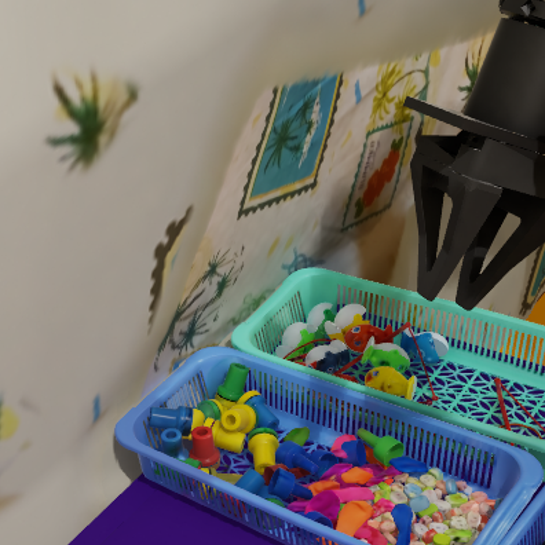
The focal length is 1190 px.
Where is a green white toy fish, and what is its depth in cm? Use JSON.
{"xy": [387, 357], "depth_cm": 93.2}
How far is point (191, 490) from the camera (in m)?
0.859
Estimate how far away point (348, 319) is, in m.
0.975
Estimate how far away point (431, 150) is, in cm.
65.6
